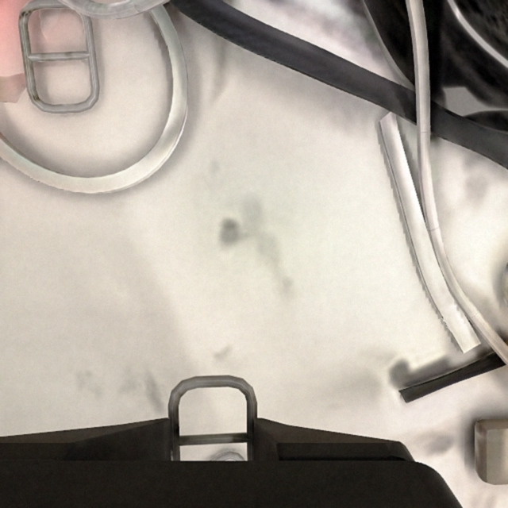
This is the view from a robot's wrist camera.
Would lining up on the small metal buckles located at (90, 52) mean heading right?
Nope
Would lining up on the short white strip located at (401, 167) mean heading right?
Yep
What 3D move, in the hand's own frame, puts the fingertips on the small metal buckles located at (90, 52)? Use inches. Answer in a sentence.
The hand-frame displacement from the fingertips to the small metal buckles located at (90, 52) is 1.8 inches left, 4.6 inches up and 1.9 inches forward.
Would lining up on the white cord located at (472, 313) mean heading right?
Yep
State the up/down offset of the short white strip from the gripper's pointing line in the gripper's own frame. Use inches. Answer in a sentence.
The gripper's vertical error to the short white strip, expressed in its own frame, is 3.1 inches up.
